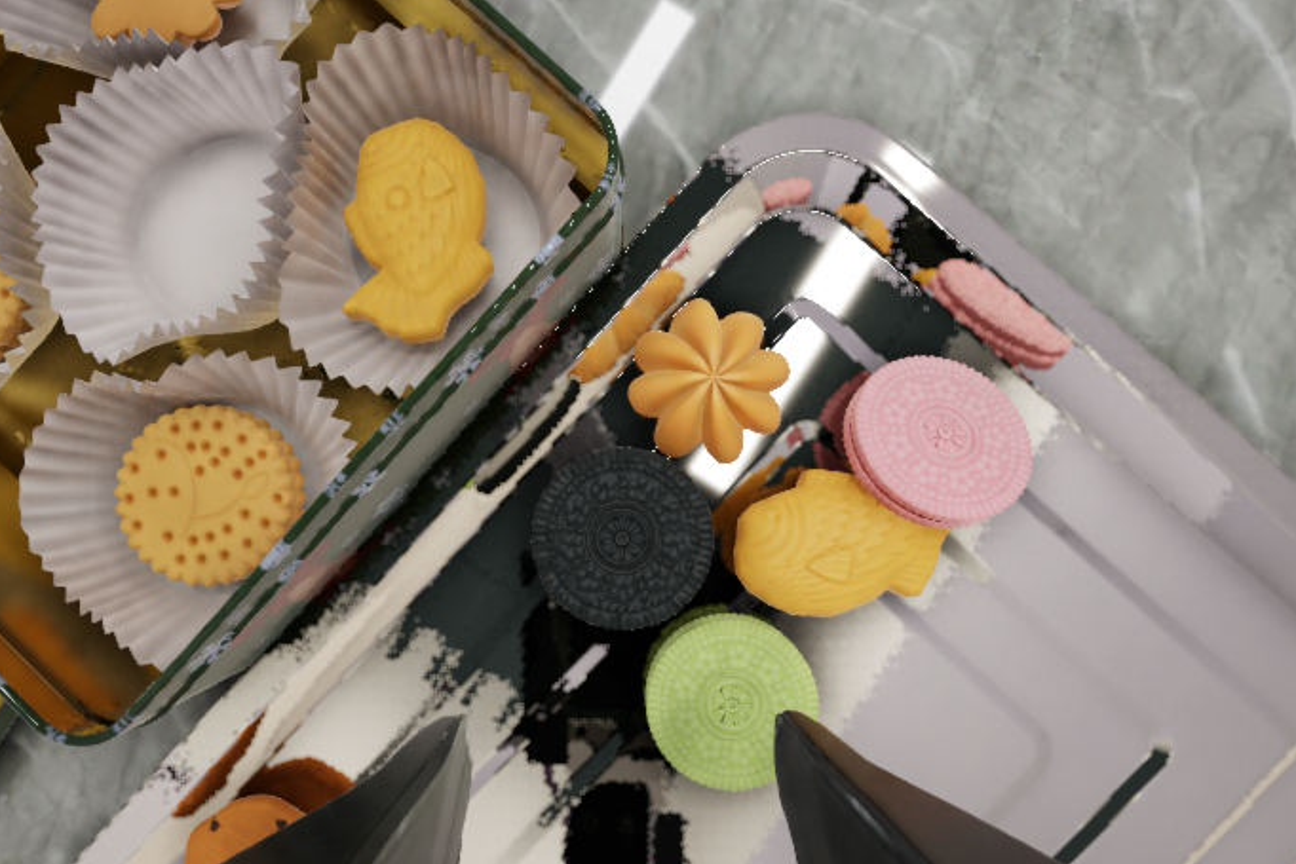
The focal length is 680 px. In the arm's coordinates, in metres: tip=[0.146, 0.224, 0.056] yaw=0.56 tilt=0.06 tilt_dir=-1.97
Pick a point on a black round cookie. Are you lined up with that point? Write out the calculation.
Black round cookie: at (654, 544)
Spot straight below the gripper: (629, 690)
Gap right in the picture ≈ 0.006 m
Gap up in the picture ≈ 0.041 m
Picture right, in the arm's axes = (cos(yaw), sin(yaw)) = (cos(0.56), sin(0.56)) = (0.847, 0.531)
Picture up, in the arm's axes = (-sin(yaw), cos(yaw)) = (-0.531, 0.847)
Move = gap right · picture right + gap up · picture up = 0.006 · (0.847, 0.531) + 0.041 · (-0.531, 0.847) = (-0.017, 0.038) m
Target = tip + move = (0.146, 0.224) + (-0.017, 0.038) = (0.129, 0.262) m
Length of the move = √((-0.017)² + 0.038²) = 0.042 m
Lined up (within 0.02 m)? 0.042 ≥ 0.02, so no
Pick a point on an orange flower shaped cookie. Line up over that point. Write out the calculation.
Orange flower shaped cookie: at (711, 365)
Spot straight below the gripper: (629, 690)
Gap right in the picture ≈ 0.020 m
Gap up in the picture ≈ 0.087 m
Picture right, in the arm's axes = (cos(yaw), sin(yaw)) = (cos(0.56), sin(0.56)) = (0.847, 0.531)
Picture up, in the arm's axes = (-sin(yaw), cos(yaw)) = (-0.531, 0.847)
Move = gap right · picture right + gap up · picture up = 0.020 · (0.847, 0.531) + 0.087 · (-0.531, 0.847) = (-0.029, 0.084) m
Target = tip + move = (0.146, 0.224) + (-0.029, 0.084) = (0.117, 0.308) m
Length of the move = √((-0.029)² + 0.084²) = 0.089 m
Lined up already (within 0.02 m)? 0.089 ≥ 0.02, so no
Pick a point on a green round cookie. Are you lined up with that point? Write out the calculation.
Green round cookie: at (742, 669)
Spot straight below the gripper: (629, 690)
Gap right in the picture ≈ 0.028 m
Gap up in the picture ≈ 0.009 m
Picture right, in the arm's axes = (cos(yaw), sin(yaw)) = (cos(0.56), sin(0.56)) = (0.847, 0.531)
Picture up, in the arm's axes = (-sin(yaw), cos(yaw)) = (-0.531, 0.847)
Move = gap right · picture right + gap up · picture up = 0.028 · (0.847, 0.531) + 0.009 · (-0.531, 0.847) = (0.019, 0.022) m
Target = tip + move = (0.146, 0.224) + (0.019, 0.022) = (0.165, 0.246) m
Length of the move = √(0.019² + 0.022²) = 0.029 m
Lined up (within 0.02 m)? 0.029 ≥ 0.02, so no
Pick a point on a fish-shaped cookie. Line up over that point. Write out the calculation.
Fish-shaped cookie: at (827, 538)
Spot straight below the gripper: (629, 690)
Gap right in the picture ≈ 0.047 m
Gap up in the picture ≈ 0.045 m
Picture right, in the arm's axes = (cos(yaw), sin(yaw)) = (cos(0.56), sin(0.56)) = (0.847, 0.531)
Picture up, in the arm's axes = (-sin(yaw), cos(yaw)) = (-0.531, 0.847)
Move = gap right · picture right + gap up · picture up = 0.047 · (0.847, 0.531) + 0.045 · (-0.531, 0.847) = (0.016, 0.063) m
Target = tip + move = (0.146, 0.224) + (0.016, 0.063) = (0.162, 0.287) m
Length of the move = √(0.016² + 0.063²) = 0.065 m
Lined up already (within 0.02 m)? 0.065 ≥ 0.02, so no
